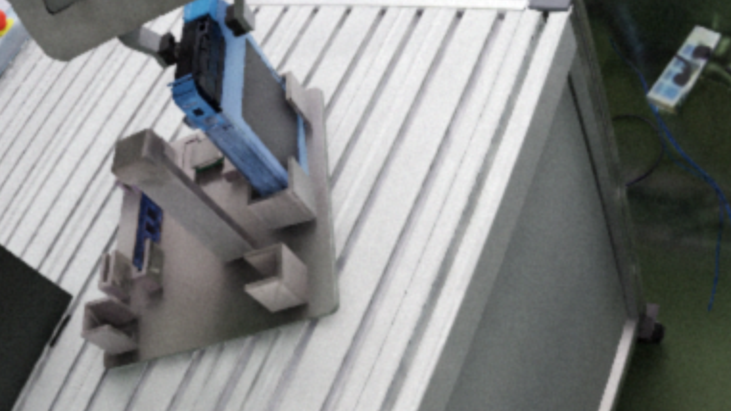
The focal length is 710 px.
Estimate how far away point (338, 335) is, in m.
0.46
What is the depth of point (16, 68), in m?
0.89
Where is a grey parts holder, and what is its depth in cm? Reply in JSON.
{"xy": [208, 290], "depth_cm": 51.5}
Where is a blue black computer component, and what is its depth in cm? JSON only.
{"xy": [259, 123], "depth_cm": 49.2}
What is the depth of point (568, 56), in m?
0.57
